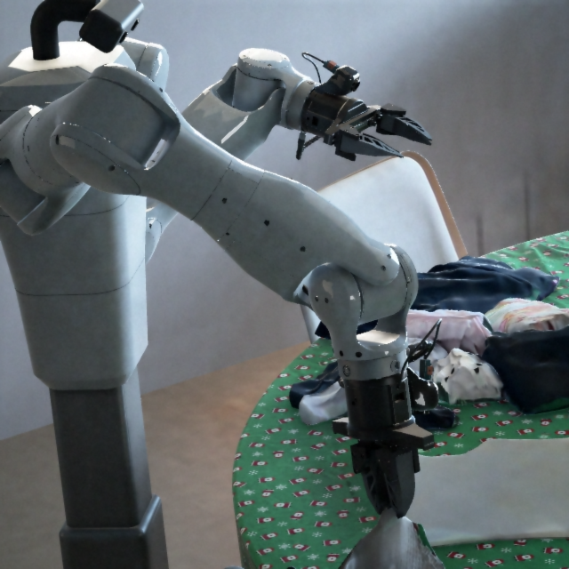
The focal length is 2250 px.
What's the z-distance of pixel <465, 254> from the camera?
about 373 cm
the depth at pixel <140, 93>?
about 233 cm
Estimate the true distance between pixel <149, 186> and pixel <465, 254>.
about 146 cm
